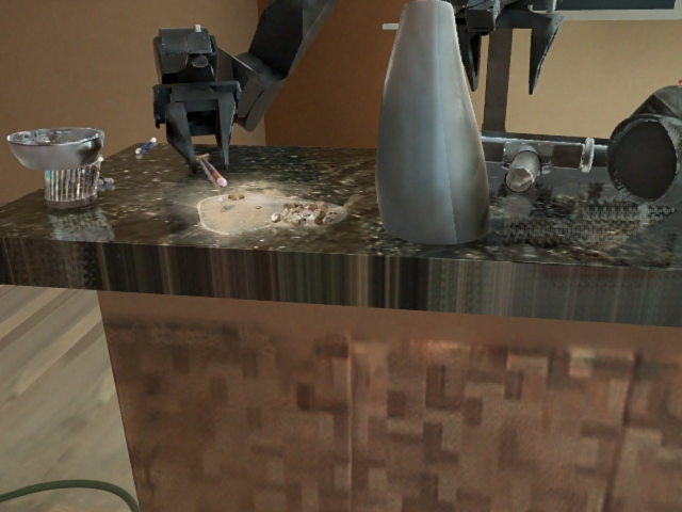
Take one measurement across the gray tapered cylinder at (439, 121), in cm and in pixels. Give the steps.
True size ≈ 8.1 cm
Edge pixels: (378, 126), (475, 119)
Size in pixels = √((475 - 378)² + (126 - 119)²) = 97 px
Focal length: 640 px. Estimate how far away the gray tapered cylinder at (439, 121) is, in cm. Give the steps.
Distance from the camera = focal length · true size / size in pixels = 640 · 8.1 / 97 = 53.4 cm
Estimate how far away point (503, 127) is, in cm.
124.6
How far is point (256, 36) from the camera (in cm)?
111.5
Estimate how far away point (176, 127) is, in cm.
73.4
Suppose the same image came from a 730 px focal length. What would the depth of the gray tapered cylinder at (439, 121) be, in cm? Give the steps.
Distance from the camera = focal length · true size / size in pixels = 730 · 8.1 / 97 = 61.0 cm
